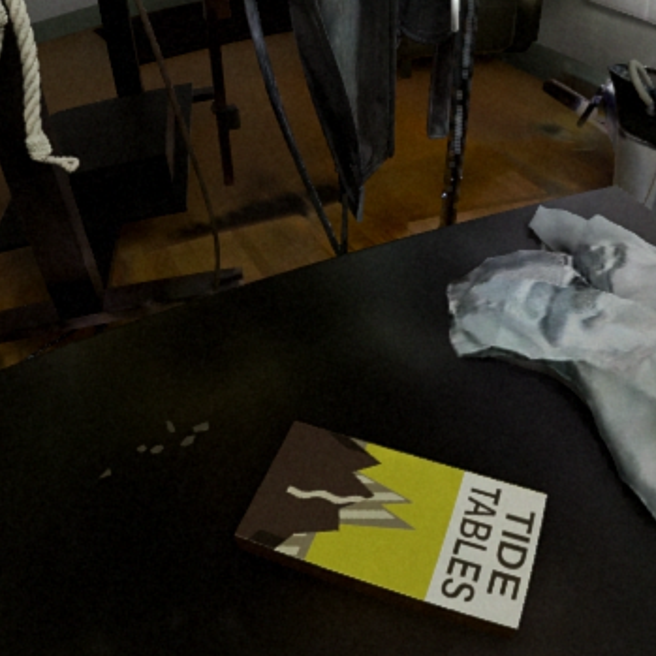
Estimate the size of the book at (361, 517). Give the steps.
Real size ≈ 17.1 cm
Opposite edges: (259, 488), (531, 567)
Size in pixels = √((531 − 259)² + (567 − 488)²) = 283 px
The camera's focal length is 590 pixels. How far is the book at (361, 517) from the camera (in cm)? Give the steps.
Distance = focal length × real size / size in pixels = 590 × 17.1 / 283 = 35.7 cm
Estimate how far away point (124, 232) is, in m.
1.42
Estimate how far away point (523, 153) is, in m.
1.60
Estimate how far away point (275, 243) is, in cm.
133.1
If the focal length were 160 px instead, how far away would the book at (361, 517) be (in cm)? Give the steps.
Distance = focal length × real size / size in pixels = 160 × 17.1 / 283 = 9.7 cm
